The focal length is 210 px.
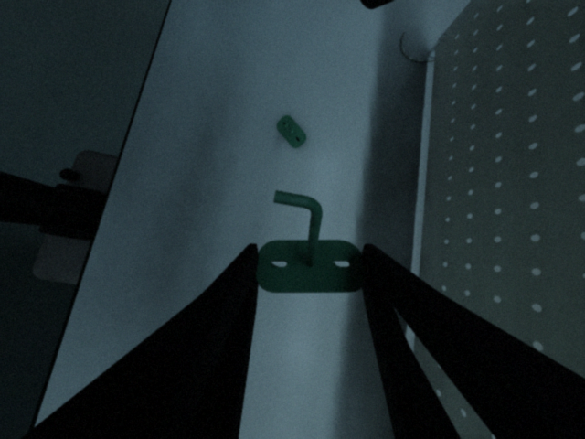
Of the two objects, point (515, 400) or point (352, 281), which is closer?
point (515, 400)

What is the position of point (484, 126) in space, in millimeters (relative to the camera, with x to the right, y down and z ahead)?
(203, -98, 217)

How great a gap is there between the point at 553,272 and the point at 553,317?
0.031m

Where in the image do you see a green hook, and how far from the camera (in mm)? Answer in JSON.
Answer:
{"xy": [304, 267], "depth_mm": 83}

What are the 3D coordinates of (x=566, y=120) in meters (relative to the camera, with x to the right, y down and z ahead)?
(0.206, -0.075, 0.155)

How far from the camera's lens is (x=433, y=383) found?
0.216 metres

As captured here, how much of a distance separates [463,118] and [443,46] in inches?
5.95

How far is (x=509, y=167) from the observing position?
0.186 m

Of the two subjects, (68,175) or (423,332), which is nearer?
(423,332)

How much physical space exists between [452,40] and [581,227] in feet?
0.992

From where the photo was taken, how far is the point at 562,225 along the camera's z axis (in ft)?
0.477

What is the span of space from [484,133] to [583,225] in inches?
4.88

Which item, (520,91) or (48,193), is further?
(48,193)

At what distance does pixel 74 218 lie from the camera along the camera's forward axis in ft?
1.960

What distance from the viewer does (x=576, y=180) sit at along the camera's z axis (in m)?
0.143

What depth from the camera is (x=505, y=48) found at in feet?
0.694

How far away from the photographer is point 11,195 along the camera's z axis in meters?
0.442

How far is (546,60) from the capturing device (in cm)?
17.5
